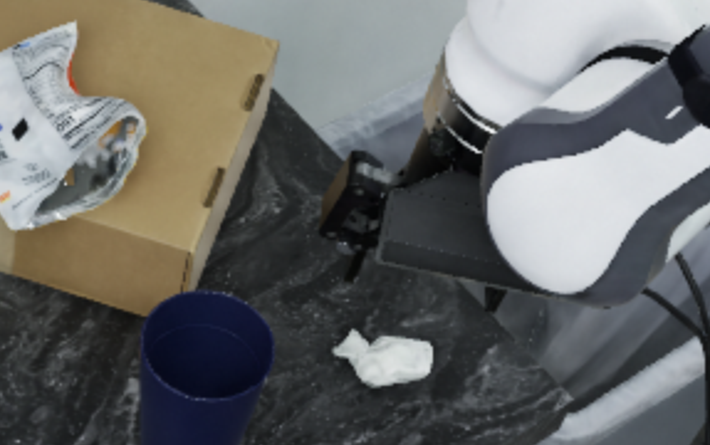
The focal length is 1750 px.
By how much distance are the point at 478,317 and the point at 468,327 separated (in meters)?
0.012

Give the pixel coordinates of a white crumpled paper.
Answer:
(416, 359)

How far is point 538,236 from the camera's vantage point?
80.8 centimetres

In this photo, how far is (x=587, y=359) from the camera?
179.9cm

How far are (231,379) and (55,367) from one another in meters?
0.127

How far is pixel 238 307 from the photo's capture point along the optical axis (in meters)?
1.074

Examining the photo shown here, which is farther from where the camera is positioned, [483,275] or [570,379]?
[570,379]

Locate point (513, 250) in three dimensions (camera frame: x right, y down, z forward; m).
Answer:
(0.074, 0.013, 0.826)

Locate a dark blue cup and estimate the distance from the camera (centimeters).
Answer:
(228, 359), 110.7 centimeters

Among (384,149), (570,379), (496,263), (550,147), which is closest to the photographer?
(550,147)

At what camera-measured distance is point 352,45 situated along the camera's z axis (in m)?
1.968

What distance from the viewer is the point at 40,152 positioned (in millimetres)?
1142

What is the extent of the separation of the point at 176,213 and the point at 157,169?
40mm

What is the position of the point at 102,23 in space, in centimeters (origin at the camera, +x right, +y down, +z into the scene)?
(-18.1, -14.3, 125.3)

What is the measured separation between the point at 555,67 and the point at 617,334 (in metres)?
0.915

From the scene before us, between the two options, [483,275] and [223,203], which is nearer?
[483,275]

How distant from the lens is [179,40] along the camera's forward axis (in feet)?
4.120

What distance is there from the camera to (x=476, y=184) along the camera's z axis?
954 mm

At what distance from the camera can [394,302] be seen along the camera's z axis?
4.076 feet
